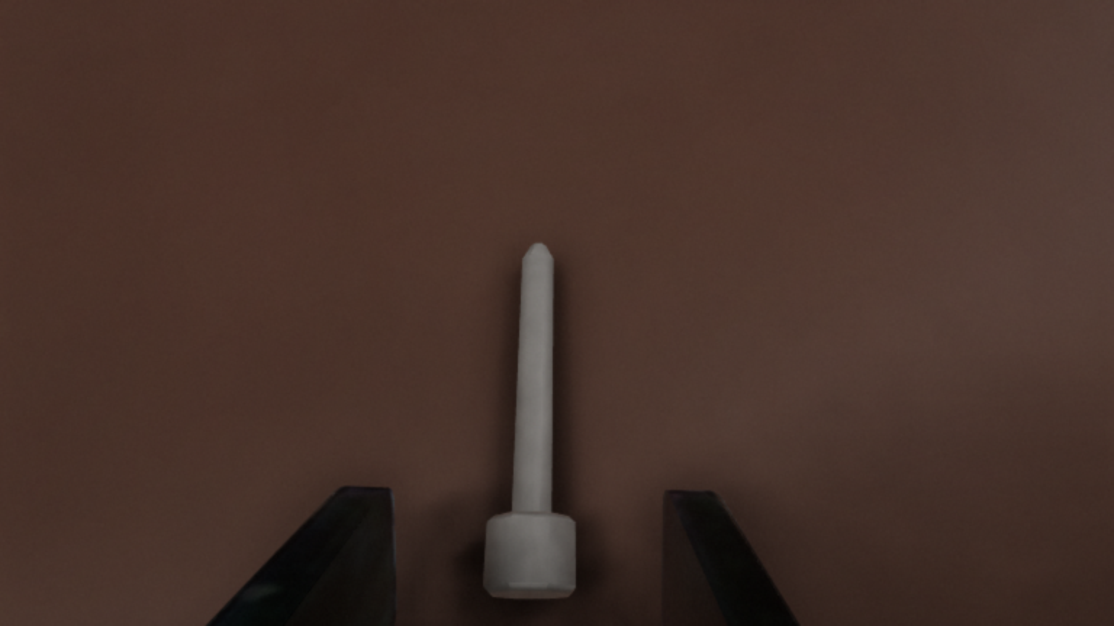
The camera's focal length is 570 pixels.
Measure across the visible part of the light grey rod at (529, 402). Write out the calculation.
Physical size: about 6.0 cm
Edge pixels: (529, 249), (529, 598)
Apparent size = 598 - 249 = 349 px
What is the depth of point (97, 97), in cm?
13.6
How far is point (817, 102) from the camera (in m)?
0.14
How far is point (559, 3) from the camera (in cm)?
15.3
